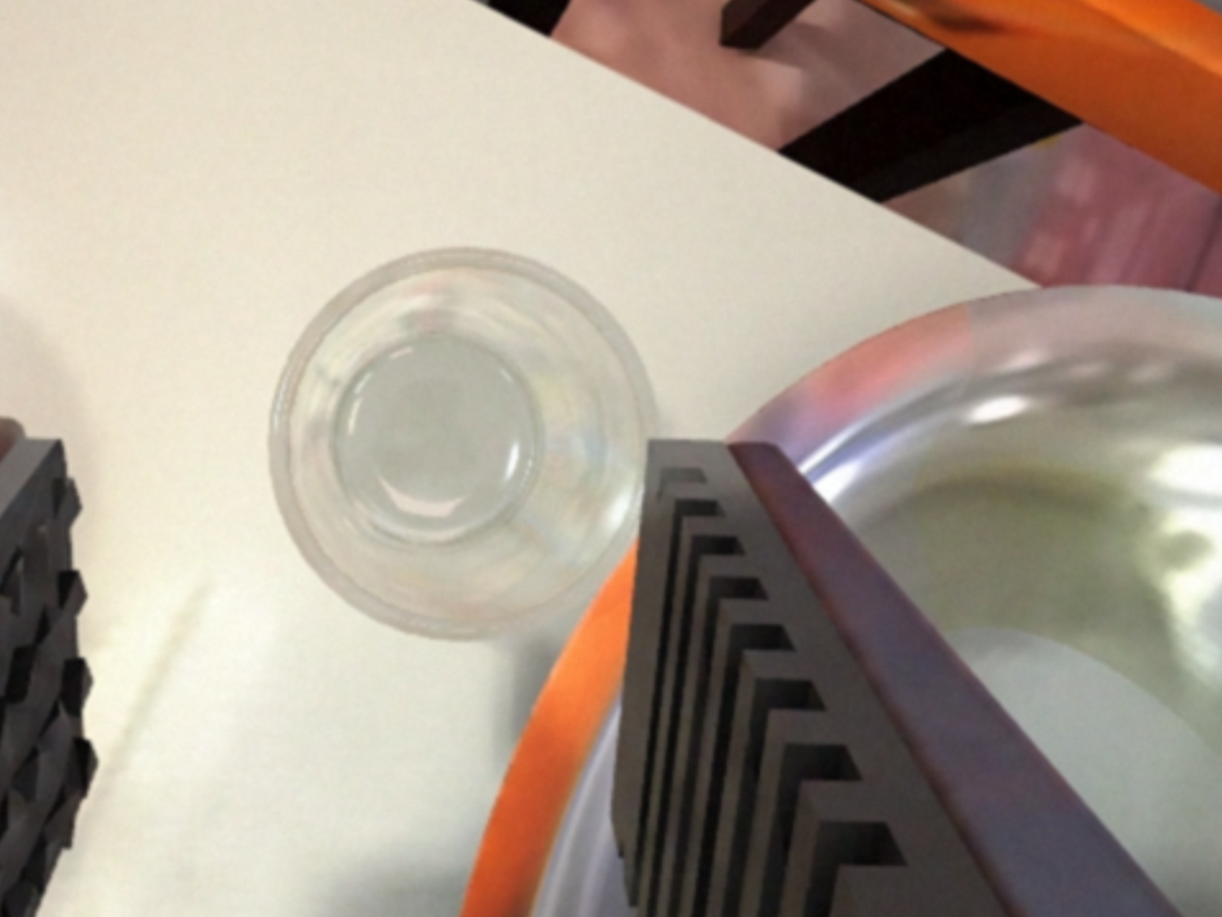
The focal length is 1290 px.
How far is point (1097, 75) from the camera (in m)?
0.232
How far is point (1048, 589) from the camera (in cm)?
22.1
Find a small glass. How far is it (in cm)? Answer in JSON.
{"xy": [463, 443], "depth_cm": 20.5}
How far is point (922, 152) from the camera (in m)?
0.340
